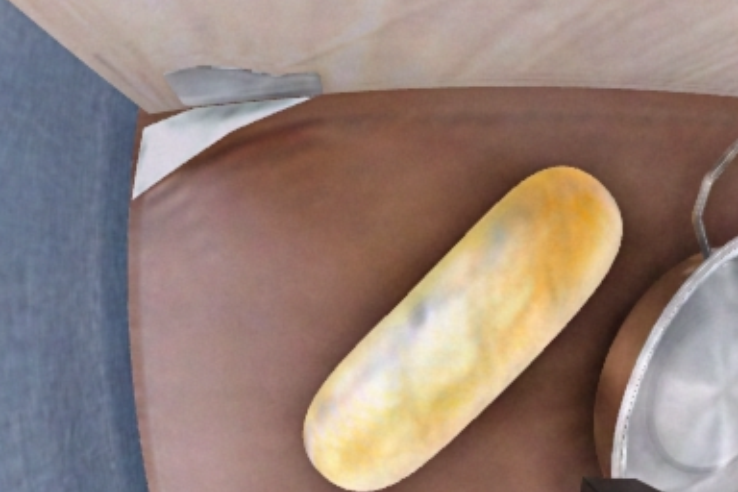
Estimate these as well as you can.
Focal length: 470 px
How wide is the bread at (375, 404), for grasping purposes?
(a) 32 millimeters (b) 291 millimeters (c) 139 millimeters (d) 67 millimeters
a

